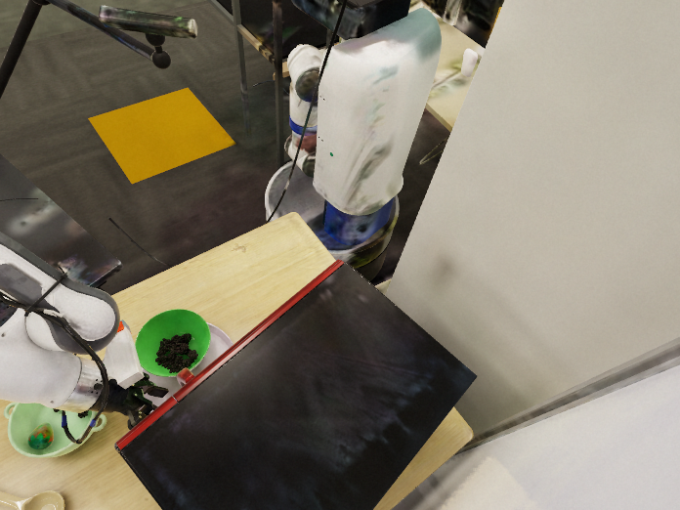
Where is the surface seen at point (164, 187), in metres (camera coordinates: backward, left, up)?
(-2.368, 0.933, 0.361)

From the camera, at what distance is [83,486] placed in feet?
2.808

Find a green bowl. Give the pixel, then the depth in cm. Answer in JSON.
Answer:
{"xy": [196, 324], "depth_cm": 102.1}

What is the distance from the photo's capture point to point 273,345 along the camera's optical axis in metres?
0.746

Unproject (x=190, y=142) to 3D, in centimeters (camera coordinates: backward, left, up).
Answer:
(-257.4, 86.7, 65.2)

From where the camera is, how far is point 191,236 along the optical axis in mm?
2203

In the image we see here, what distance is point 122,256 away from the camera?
2.103 metres

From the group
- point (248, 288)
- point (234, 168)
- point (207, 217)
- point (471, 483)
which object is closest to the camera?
point (471, 483)

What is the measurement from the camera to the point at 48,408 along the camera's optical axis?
0.927 m

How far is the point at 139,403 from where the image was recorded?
0.826 meters

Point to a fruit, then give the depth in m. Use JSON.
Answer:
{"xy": [45, 435], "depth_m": 0.864}

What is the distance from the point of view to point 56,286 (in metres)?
0.642

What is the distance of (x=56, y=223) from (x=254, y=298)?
0.652 meters

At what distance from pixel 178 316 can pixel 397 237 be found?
1.486 metres

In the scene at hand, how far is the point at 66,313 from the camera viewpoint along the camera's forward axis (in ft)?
2.116

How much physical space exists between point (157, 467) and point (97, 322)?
0.230 metres

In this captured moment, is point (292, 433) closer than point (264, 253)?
Yes

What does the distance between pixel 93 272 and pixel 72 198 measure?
1.305 m
